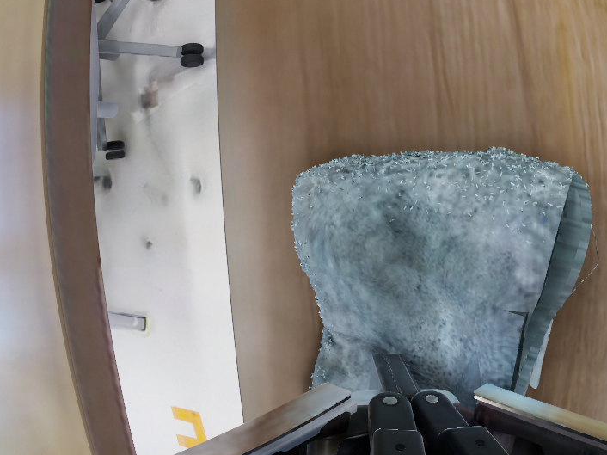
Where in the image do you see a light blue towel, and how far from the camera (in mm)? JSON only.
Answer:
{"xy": [449, 222], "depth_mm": 125}

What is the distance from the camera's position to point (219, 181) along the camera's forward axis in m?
1.14

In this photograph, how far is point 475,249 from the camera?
120 millimetres

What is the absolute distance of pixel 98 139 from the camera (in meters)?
1.23

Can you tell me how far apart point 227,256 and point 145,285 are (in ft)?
3.87

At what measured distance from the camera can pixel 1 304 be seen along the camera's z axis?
125mm

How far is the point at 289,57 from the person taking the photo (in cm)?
20.8

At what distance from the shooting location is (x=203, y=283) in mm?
1197

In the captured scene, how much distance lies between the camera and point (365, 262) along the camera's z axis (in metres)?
0.15

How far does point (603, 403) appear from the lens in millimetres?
148

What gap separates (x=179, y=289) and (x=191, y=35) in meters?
0.72

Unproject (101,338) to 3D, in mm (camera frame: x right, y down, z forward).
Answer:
(-56, 29, 113)

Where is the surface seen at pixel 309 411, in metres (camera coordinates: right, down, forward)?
(0.002, 0.045, 0.104)

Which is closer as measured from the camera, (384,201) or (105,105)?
(384,201)

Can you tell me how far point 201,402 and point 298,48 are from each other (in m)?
1.25

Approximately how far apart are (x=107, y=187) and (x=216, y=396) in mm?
751

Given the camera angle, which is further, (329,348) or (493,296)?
(329,348)

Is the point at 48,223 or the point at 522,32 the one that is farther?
the point at 522,32
